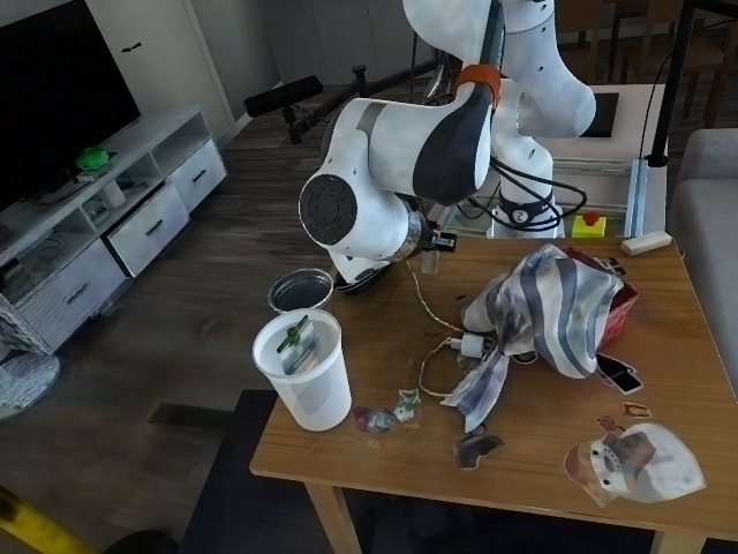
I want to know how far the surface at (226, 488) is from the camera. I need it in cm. About 121.9cm.
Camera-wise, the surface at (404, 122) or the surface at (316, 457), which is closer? The surface at (404, 122).
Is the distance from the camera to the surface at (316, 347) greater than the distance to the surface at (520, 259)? No.
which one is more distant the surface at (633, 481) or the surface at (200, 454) The surface at (200, 454).
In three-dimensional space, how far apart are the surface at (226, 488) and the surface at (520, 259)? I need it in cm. About 91.4cm.
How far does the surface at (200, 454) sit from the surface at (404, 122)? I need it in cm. About 165.3cm.
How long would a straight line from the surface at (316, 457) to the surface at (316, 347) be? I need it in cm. About 14.4cm.
